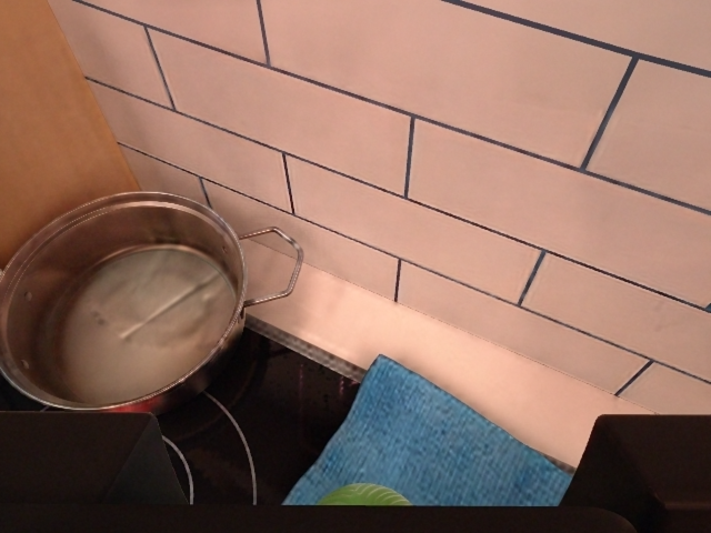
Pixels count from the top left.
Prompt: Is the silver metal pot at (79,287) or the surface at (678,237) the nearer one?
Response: The surface at (678,237)

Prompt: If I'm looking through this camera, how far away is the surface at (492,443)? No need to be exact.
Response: About 8 inches

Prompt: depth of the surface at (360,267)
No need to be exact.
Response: About 10 inches

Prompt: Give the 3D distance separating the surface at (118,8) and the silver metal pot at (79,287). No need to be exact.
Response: About 5 inches

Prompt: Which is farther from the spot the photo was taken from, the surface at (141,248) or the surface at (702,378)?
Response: The surface at (141,248)

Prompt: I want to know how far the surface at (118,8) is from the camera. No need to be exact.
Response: About 7 inches

